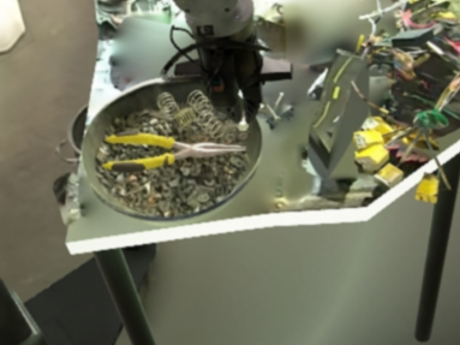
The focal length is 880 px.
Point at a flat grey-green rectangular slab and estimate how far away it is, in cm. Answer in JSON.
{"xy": [335, 116], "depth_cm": 117.2}
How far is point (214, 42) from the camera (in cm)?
101.5
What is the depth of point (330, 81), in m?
1.193
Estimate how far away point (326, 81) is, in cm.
119.4
